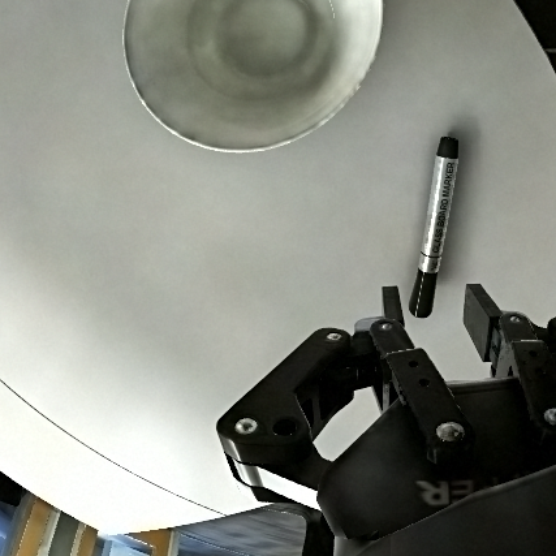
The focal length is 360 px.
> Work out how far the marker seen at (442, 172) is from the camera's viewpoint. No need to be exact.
20 centimeters
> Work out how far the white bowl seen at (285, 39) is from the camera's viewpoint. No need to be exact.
17 centimeters
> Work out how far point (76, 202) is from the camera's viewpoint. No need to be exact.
26 centimeters
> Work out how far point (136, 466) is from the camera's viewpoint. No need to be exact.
52 centimeters
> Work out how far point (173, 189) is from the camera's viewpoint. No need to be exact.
25 centimeters
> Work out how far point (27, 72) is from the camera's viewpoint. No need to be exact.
21 centimeters
